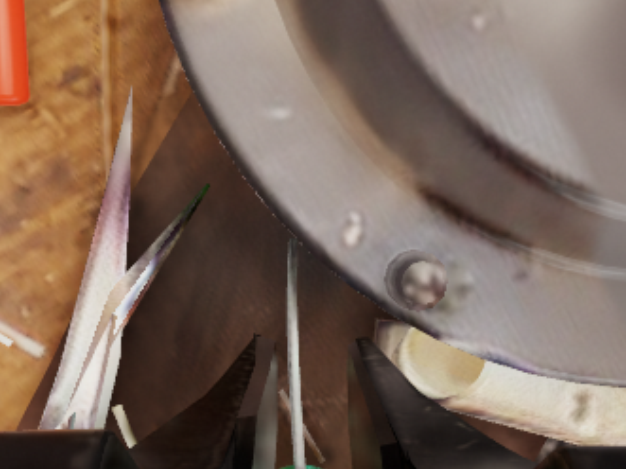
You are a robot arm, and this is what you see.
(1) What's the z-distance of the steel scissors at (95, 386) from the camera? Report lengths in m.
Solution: Approximately 0.156 meters.
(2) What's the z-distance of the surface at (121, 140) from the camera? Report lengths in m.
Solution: Approximately 0.152 meters.
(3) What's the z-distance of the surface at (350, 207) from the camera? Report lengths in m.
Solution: Approximately 0.119 meters.
